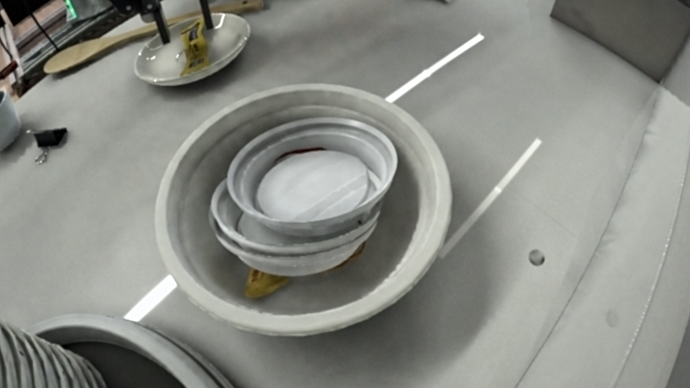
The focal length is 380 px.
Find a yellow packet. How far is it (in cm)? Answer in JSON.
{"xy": [190, 37], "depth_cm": 31.8}
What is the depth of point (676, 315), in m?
0.101
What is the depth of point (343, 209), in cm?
19.9
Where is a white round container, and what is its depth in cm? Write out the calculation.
Location: (295, 208)
Edge pixels: (229, 191), (396, 163)
Apparent size = sqrt((396 - 229)^2 + (191 - 163)^2) = 169 px
Physical size ≈ 9.2 cm
Depth = focal length * physical size / apparent size = 380 * 9.2 / 169 = 20.7 cm
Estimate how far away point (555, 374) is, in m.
0.143
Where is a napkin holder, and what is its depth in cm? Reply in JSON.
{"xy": [645, 30], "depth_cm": 30.8}
